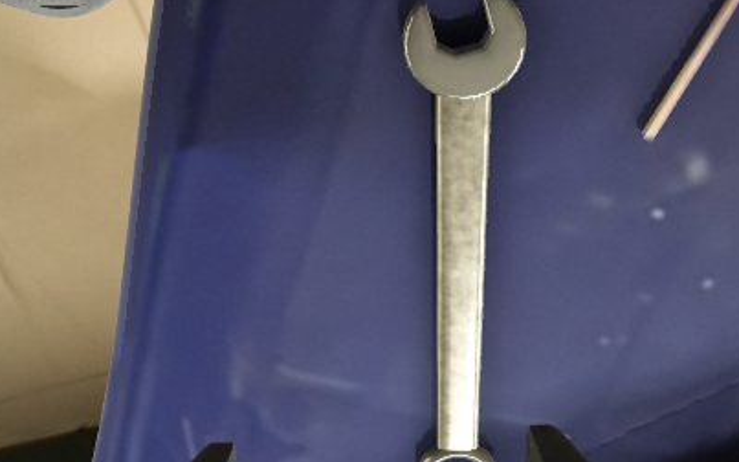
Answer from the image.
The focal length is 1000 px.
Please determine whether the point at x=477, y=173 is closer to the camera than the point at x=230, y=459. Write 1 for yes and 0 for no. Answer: 0
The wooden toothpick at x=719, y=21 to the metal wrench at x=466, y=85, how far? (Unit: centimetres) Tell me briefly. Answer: They're about 5 cm apart.
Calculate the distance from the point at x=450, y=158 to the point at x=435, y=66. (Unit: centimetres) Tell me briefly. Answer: About 2 cm, straight-line.
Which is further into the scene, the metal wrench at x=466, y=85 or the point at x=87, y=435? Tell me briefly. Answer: The point at x=87, y=435 is the more distant one.
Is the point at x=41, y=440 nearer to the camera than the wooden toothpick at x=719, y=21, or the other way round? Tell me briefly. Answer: The closer one is the wooden toothpick at x=719, y=21.
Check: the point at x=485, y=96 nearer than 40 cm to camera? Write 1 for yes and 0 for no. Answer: 1
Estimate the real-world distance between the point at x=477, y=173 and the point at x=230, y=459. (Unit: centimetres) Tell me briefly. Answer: Around 10 cm, point to point.
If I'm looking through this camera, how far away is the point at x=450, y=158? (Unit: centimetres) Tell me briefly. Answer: It's 19 cm away.
